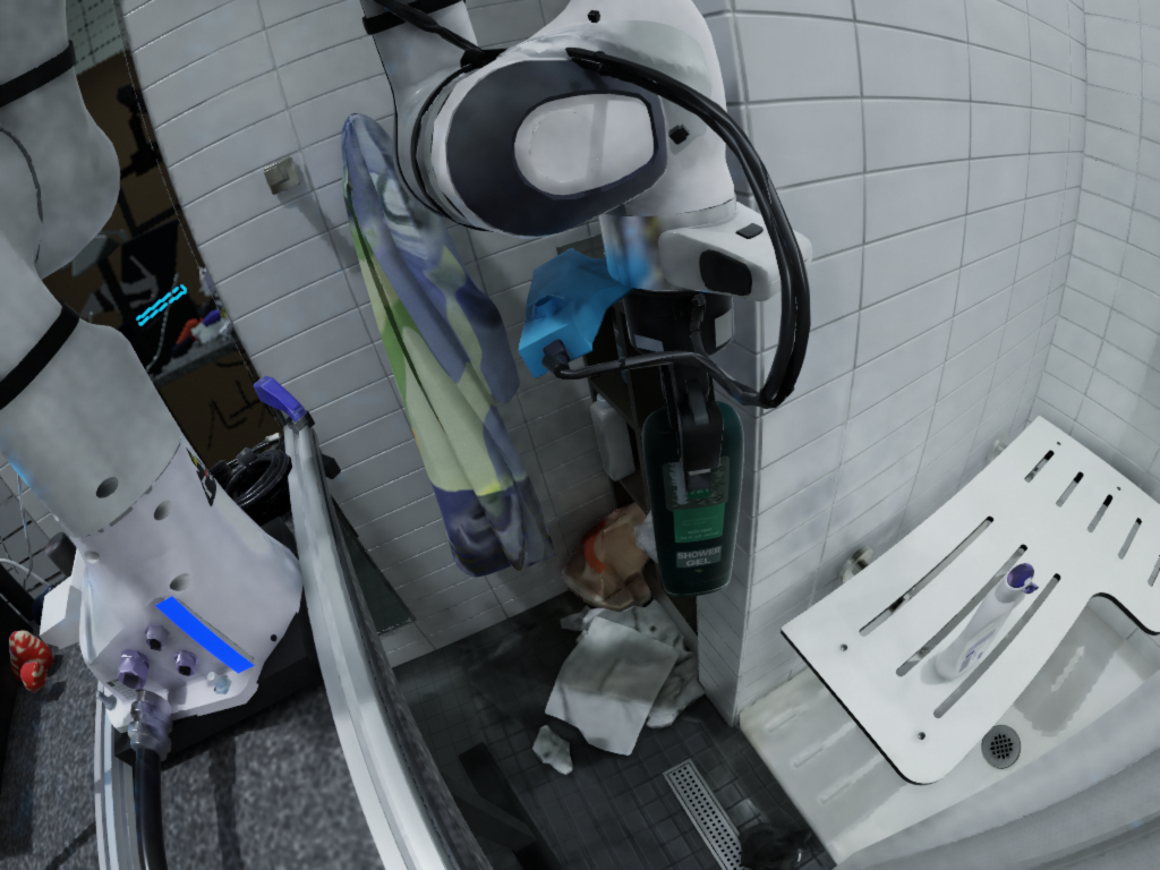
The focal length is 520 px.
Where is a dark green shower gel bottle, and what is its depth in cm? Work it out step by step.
Location: (694, 560)
Edges: (650, 505), (740, 494)
Apparent span = √((740 - 650)² + (505 - 494)²) = 91 px
Real span ≈ 7.9 cm
Depth = focal length × real span / apparent span = 520 × 7.9 / 91 = 45.1 cm
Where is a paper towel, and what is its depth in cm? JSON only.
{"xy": [600, 675], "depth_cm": 115.6}
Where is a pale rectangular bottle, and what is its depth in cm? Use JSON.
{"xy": [606, 431], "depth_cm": 109.1}
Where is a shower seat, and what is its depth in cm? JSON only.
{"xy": [903, 741], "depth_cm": 52.6}
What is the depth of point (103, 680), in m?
0.239
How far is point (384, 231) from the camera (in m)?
0.667
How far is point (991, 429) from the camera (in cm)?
86.2
